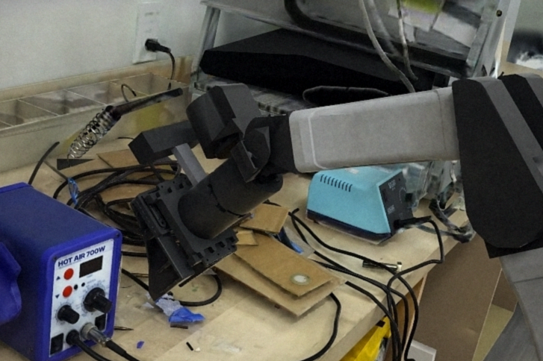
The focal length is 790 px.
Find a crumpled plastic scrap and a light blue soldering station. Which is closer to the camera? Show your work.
Crumpled plastic scrap: pixel (165, 304), depth ≈ 94.9 cm
Light blue soldering station: pixel (376, 209), depth ≈ 120.8 cm
Compare the depths: 94.9 < 120.8
Answer: crumpled plastic scrap
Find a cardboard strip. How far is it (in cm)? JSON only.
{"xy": [287, 264], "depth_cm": 103.3}
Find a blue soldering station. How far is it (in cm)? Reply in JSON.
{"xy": [22, 284], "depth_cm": 78.7}
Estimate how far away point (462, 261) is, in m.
2.23
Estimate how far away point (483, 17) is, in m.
1.34
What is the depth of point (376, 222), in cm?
121.4
